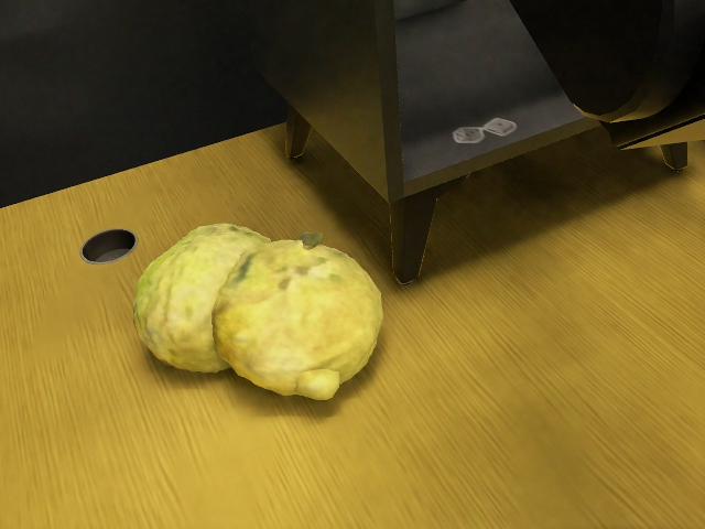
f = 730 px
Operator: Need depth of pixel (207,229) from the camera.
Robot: Approximately 65.7 cm.
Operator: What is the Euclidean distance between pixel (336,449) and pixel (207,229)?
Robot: Approximately 22.7 cm.
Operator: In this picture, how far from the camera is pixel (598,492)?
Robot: Approximately 52.5 cm.
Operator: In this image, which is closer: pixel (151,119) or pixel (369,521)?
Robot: Pixel (369,521).
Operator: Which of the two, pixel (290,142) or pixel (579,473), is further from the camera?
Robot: Pixel (290,142).
